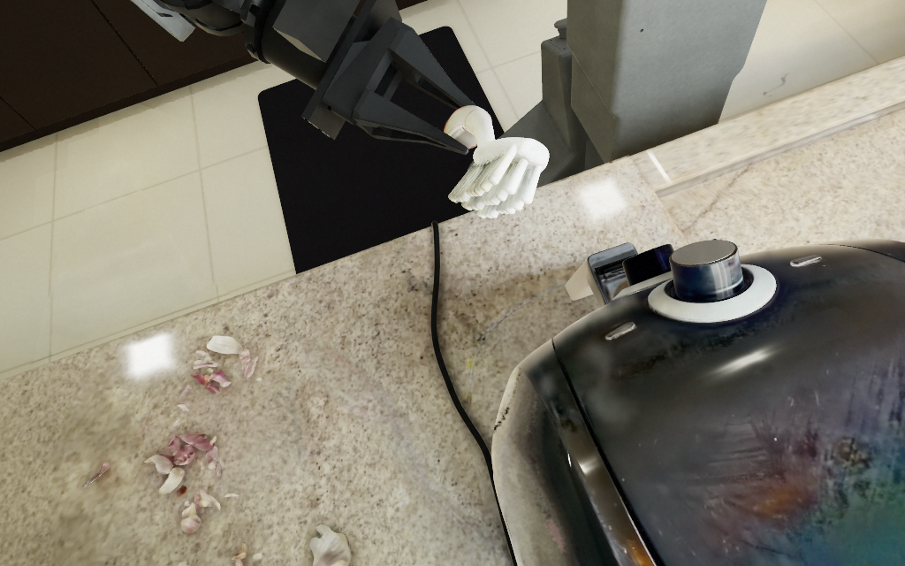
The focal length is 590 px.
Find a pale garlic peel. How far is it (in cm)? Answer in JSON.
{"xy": [160, 461], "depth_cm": 54.5}
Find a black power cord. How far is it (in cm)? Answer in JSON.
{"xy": [435, 287], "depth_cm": 60.0}
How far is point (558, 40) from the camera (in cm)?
109.0
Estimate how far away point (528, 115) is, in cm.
125.3
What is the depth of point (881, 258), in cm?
28.0
